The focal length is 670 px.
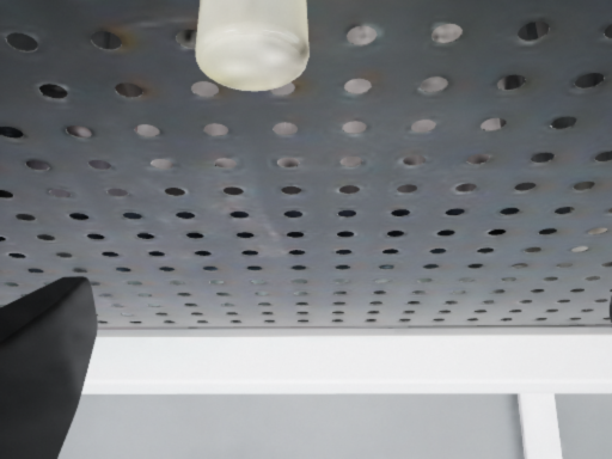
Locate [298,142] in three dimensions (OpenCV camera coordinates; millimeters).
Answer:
(-2, -21, 161)

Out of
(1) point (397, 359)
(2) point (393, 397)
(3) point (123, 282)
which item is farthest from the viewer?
(2) point (393, 397)

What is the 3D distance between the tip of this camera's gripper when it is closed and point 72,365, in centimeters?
4.5

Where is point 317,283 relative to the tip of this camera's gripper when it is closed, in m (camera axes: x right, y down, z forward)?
(-0.003, 0.009, 0.150)

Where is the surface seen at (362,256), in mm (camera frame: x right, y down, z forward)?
(20, 9, 233)

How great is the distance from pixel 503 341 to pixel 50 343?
29.1cm

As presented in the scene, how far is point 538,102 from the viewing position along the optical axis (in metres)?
0.146

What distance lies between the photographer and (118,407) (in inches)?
45.95

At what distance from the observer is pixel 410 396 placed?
3.820ft

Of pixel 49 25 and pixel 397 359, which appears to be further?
pixel 397 359

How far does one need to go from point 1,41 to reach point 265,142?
0.061m

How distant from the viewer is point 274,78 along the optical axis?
2.79 inches

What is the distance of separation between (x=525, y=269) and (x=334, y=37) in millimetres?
151

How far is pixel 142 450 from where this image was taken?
1137 millimetres

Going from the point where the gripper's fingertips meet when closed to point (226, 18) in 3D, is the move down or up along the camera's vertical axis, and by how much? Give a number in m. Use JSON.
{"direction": "up", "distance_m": 0.032}

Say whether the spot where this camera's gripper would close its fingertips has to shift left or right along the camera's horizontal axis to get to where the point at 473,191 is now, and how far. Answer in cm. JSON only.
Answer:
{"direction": "right", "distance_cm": 3.9}

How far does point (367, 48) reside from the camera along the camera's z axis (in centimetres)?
12.9

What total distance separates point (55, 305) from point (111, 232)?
0.392 feet

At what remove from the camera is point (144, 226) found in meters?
0.207

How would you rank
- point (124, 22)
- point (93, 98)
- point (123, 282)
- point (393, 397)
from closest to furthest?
point (124, 22) < point (93, 98) < point (123, 282) < point (393, 397)

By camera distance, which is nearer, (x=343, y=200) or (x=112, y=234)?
(x=343, y=200)

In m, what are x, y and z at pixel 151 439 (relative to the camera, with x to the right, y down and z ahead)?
(-0.264, 0.358, 1.144)

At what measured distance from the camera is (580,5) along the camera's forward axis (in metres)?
0.119

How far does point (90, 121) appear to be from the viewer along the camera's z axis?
5.97 inches

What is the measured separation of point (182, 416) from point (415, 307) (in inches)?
37.28

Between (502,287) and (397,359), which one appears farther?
(397,359)
